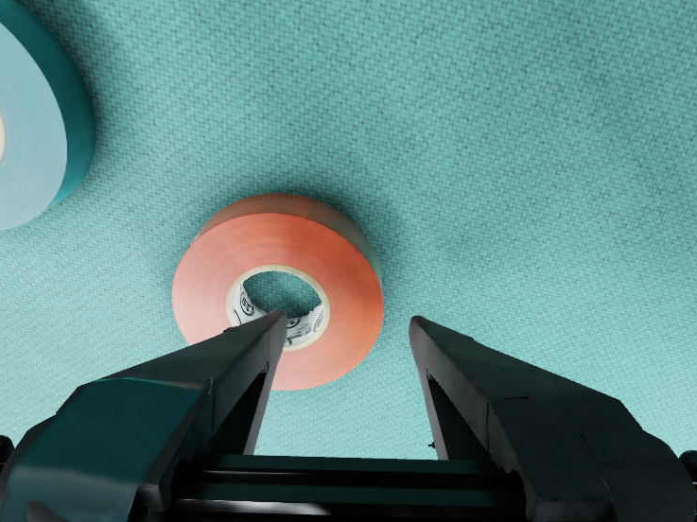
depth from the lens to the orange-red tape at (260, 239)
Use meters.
Looks like 0.159 m.
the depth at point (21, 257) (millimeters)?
About 185 mm from the camera.
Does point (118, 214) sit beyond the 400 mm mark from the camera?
No.
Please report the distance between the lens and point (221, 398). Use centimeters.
Close to 10.0 cm.
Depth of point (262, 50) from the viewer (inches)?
Roughly 5.9 in from the viewpoint.
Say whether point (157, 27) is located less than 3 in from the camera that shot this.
No.
